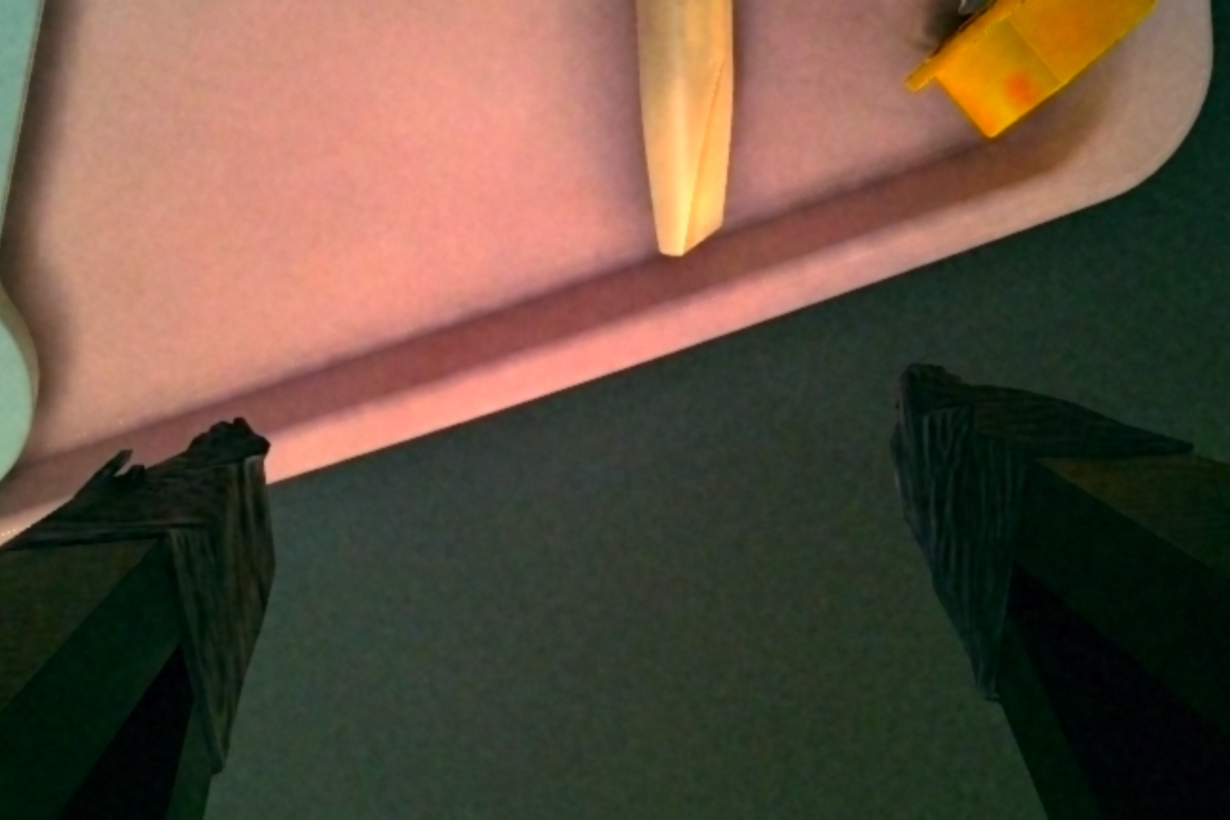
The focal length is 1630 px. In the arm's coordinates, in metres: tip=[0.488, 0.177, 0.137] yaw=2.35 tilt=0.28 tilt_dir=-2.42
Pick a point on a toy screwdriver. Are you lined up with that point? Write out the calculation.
Toy screwdriver: at (680, 124)
Going straight down, the gripper lands at: (536, 231)
Gap right in the image ≈ 0.018 m
Gap up in the image ≈ 0.016 m
Image right, in the arm's axes = (cos(yaw), sin(yaw)) = (cos(2.35), sin(2.35)) = (-0.703, 0.711)
Image up, in the arm's axes = (-sin(yaw), cos(yaw)) = (-0.711, -0.703)
Move = gap right × image right + gap up × image up = 0.018 × (-0.703, 0.711) + 0.016 × (-0.711, -0.703) = (-0.024, 0.002) m
Target = tip + move = (0.488, 0.177) + (-0.024, 0.002) = (0.464, 0.179) m
Distance to move = √((-0.024)² + 0.002²) = 0.024 m
Lined up (within 0.02 m)? 0.024 ≥ 0.02, so no
